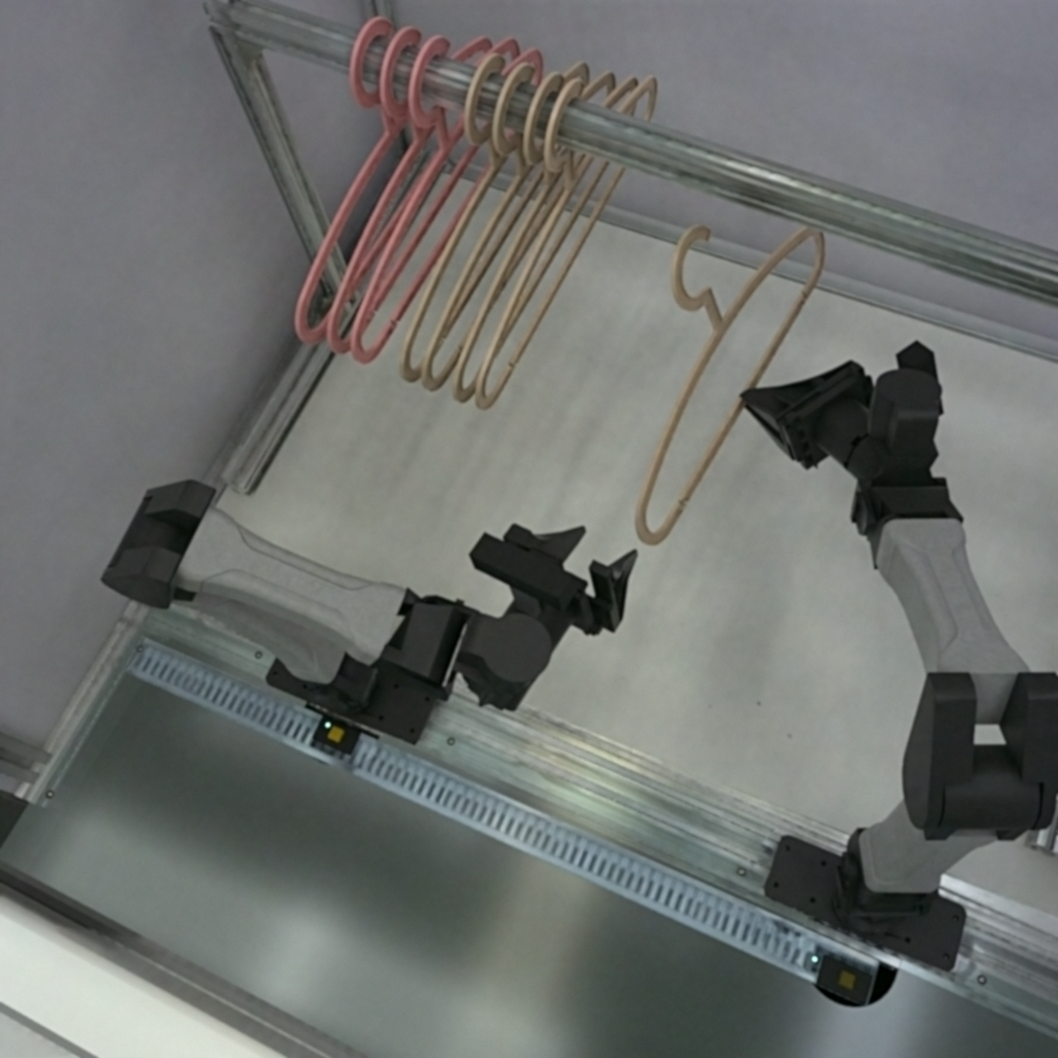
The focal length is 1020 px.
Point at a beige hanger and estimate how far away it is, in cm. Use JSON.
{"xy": [485, 403], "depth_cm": 100.5}
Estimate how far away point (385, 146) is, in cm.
102.8
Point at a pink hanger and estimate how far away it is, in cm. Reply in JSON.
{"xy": [360, 95], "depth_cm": 95.0}
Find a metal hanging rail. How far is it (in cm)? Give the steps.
Pixel: (712, 168)
Edge pixels: (805, 226), (821, 176)
Size in the image = sqrt((821 - 805)^2 + (226 - 176)^2) = 52 px
Physical size ≈ 4.1 cm
Depth = focal length * physical size / size in the image = 1020 * 4.1 / 52 = 80.4 cm
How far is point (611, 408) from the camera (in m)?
1.351
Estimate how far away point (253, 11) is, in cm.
97.1
